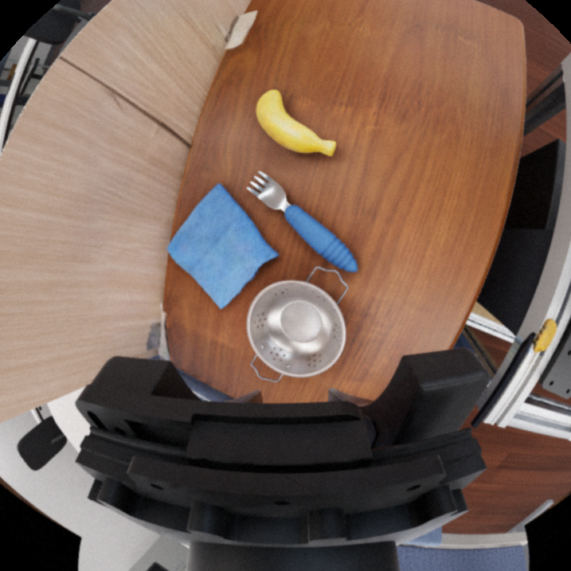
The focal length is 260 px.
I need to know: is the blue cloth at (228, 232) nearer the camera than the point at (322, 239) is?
Nope.
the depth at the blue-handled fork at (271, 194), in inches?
Roughly 10.0 in.
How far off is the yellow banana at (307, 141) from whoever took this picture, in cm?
Roughly 20.8 cm.
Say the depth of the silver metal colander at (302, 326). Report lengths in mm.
Roughly 262 mm.
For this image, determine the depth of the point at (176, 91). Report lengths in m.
Roughly 0.221 m.
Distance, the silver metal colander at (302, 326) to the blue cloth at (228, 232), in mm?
Roughly 130 mm.
